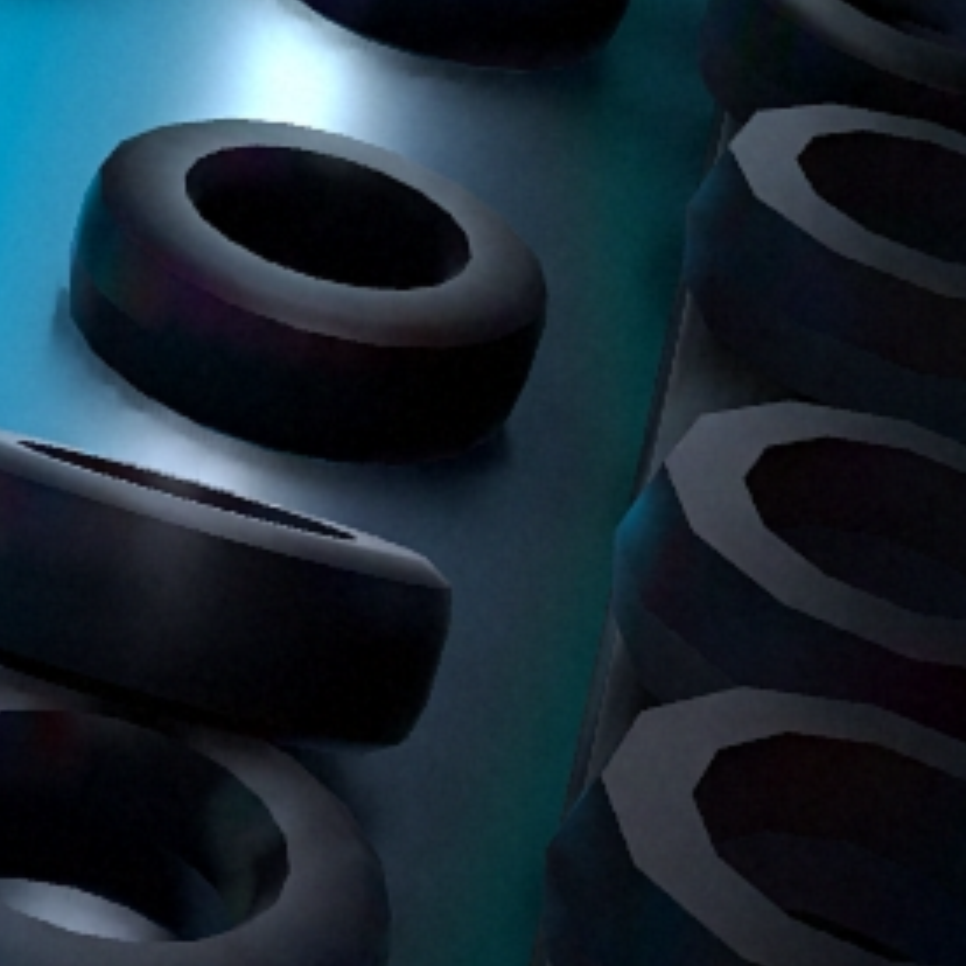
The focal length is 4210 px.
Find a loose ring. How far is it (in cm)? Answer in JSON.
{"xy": [418, 292], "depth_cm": 30.9}
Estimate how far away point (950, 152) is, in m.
0.320
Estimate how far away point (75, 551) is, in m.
0.245
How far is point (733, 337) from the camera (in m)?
0.307
